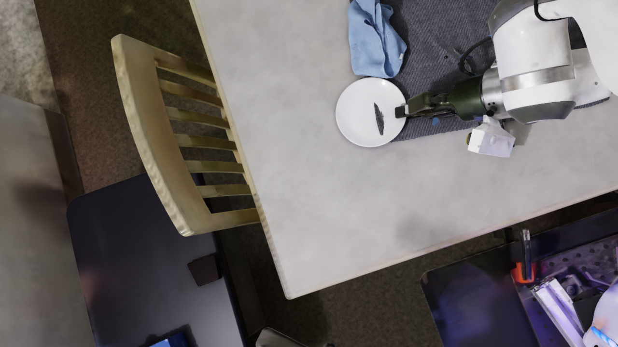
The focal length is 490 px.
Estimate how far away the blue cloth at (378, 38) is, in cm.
99.9
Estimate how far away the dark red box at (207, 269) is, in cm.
128.4
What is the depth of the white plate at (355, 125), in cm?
98.7
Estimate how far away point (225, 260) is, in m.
1.336
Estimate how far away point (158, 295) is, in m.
1.333
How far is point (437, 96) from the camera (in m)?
0.857
